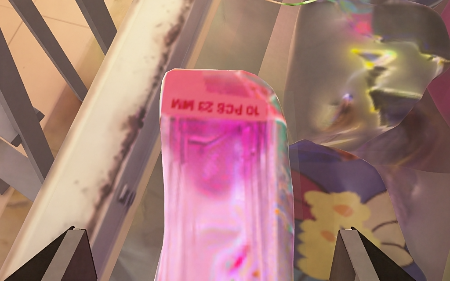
point (190, 160) horizontal side vs hand:
Left
closer to fingertips, point (217, 99) vs the pink packet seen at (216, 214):
The pink packet
lateral gap from the fingertips to point (255, 121):
Right by 1.9 cm
point (255, 121) depth along approach from the jaw tips:
4.1 cm
point (190, 160) forward distance from tips along the gripper's pointing direction:
3.0 cm
